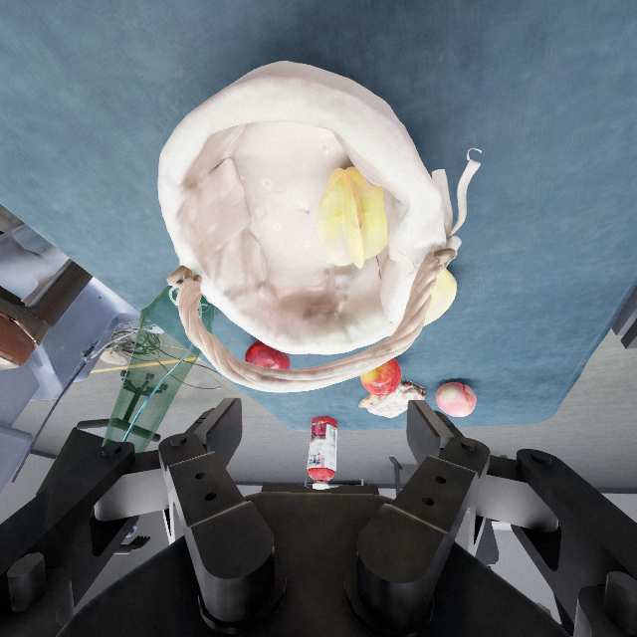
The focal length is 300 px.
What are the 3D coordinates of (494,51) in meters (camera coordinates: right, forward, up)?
(0.126, 0.215, 0.192)

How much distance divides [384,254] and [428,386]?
1.452 feet

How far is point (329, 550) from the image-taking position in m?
0.060

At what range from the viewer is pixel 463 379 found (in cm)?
60.8

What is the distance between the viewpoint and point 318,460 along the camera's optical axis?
2.518 feet

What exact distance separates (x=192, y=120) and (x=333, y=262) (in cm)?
16.5

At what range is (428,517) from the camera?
61mm

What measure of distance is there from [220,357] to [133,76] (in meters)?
0.247

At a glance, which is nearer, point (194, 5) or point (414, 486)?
point (414, 486)

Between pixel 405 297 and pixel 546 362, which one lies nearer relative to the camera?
pixel 405 297

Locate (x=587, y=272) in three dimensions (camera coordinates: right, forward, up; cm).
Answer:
(32.9, 36.6, 5.7)

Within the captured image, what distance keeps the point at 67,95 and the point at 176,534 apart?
356 millimetres

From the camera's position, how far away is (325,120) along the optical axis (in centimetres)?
15.0

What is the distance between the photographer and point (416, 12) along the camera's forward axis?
20.2 cm

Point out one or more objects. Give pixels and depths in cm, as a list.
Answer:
- cloth lined basket (292, 123): 23.8 cm
- pink peach (458, 399): 57.6 cm
- red drink bottle (320, 472): 75.3 cm

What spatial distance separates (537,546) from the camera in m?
0.082

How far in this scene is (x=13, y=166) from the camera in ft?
1.031

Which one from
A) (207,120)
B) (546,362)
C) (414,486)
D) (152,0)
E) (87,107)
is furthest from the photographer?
(546,362)
